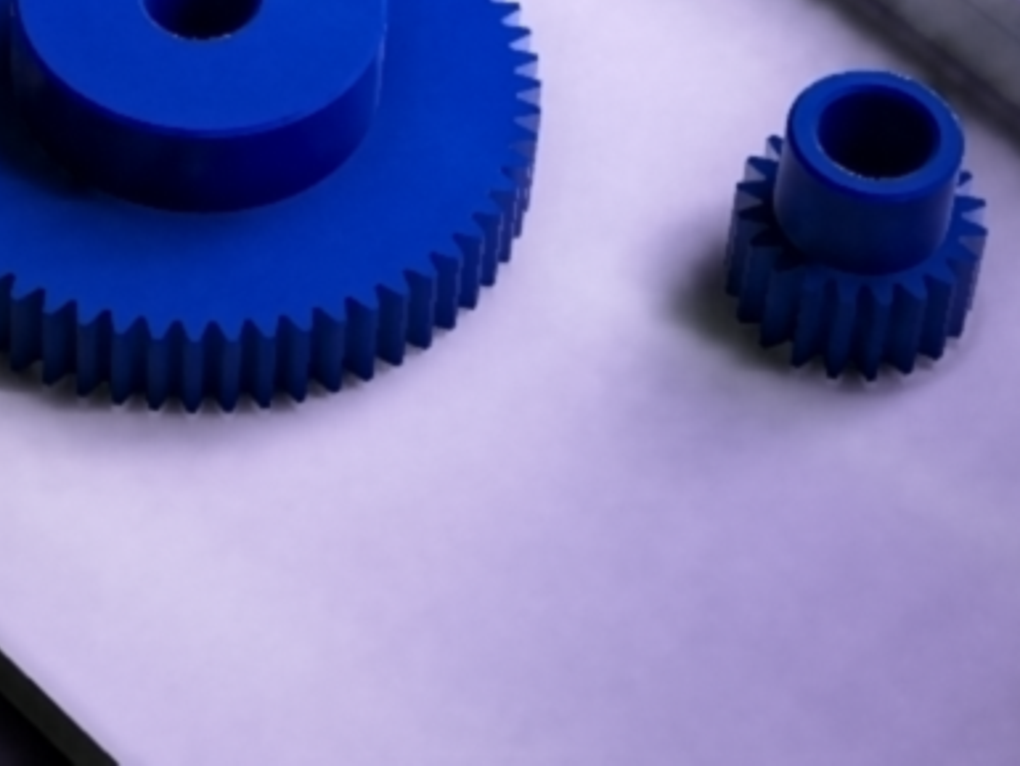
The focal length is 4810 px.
Operator: need width of the small blue gear
Robot: 2.2 cm
Operator: Let me know the depth of the small blue gear.
A. 41.9 cm B. 26.4 cm
Robot: A
